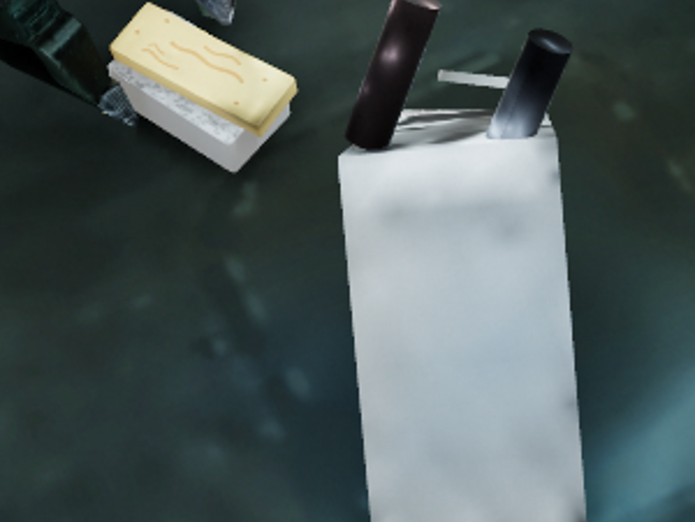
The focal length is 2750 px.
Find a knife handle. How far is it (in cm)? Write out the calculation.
Location: (362, 128)
Edges: (371, 62), (414, 78)
Size in pixels = sqrt((414 - 371)**2 + (78 - 62)**2) = 46 px
True size ~ 1.6 cm
Depth = focal length * true size / size in pixels = 2750 * 1.6 / 46 = 95.7 cm
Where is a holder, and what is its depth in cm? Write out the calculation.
Location: (515, 446)
Edges: (354, 336), (569, 319)
Size in pixels = sqrt((569 - 354)**2 + (336 - 319)**2) = 216 px
True size ~ 7.3 cm
Depth = focal length * true size / size in pixels = 2750 * 7.3 / 216 = 92.9 cm
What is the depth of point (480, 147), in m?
0.913
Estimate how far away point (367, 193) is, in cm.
92.2
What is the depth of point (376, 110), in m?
0.919
